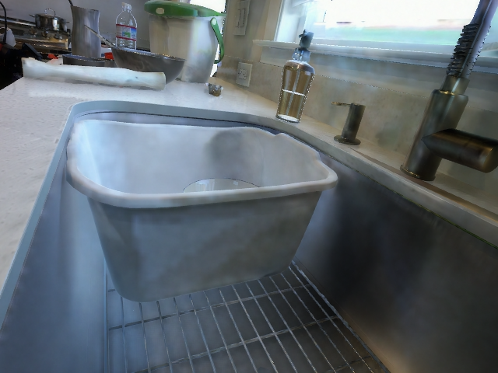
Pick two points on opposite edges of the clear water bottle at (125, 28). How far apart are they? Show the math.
Real size ≈ 6.2 cm
Opposite edges: (116, 28), (136, 28)
Apparent size = 136 - 116 = 20 px
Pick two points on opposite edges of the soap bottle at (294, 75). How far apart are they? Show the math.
Real size ≈ 6.7 cm
Opposite edges: (281, 73), (313, 78)
Apparent size = √((313 - 281)² + (78 - 73)²) = 32 px
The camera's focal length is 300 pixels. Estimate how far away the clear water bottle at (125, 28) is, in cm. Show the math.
Depth = focal length · real size / apparent size = 300 · 6.2 / 20 = 93.0 cm
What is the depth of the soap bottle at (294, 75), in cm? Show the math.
Depth = focal length · real size / apparent size = 300 · 6.7 / 32 = 62.8 cm
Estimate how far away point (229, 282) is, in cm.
46.1
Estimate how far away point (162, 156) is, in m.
0.595
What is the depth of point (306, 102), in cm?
79.3
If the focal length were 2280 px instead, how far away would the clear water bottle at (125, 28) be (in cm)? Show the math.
Depth = focal length · real size / apparent size = 2280 · 6.2 / 20 = 706.8 cm
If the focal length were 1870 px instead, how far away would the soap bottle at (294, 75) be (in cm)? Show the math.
Depth = focal length · real size / apparent size = 1870 · 6.7 / 32 = 391.5 cm
